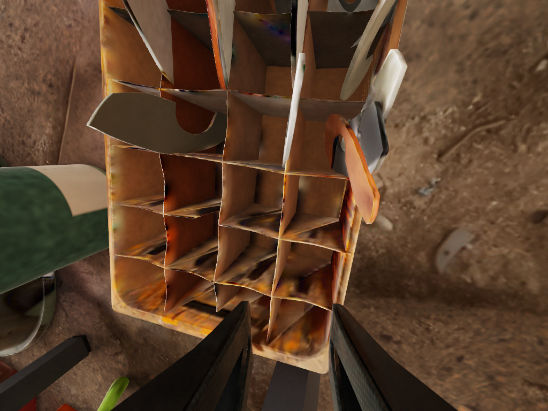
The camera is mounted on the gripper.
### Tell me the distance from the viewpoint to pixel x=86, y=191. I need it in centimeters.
The camera is 33.7 cm from pixel x=86, y=191.

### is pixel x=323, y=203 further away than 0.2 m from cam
Yep

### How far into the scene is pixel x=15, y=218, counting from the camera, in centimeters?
It's 25.9 cm away.

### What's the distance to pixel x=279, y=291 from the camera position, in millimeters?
The depth is 225 mm.

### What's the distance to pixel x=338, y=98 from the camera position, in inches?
About 10.5 in.

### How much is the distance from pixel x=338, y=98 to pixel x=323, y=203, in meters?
Roughly 0.123 m in a straight line.

